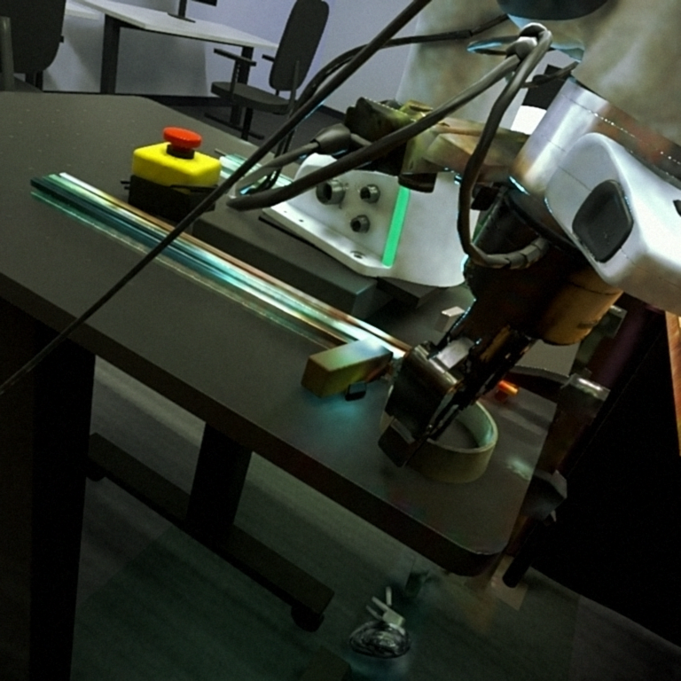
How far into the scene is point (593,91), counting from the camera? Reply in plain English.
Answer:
I'd estimate 23.2 cm.
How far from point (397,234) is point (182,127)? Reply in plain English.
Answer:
approx 63.0 cm
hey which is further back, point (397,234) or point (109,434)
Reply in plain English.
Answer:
Looks like point (109,434).
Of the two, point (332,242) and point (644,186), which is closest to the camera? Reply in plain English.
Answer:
point (644,186)
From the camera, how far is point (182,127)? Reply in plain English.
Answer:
Roughly 97.9 cm from the viewpoint.
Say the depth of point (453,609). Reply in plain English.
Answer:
Point (453,609) sits about 131.6 cm away.
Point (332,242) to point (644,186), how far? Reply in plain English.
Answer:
About 35.4 cm, straight-line.
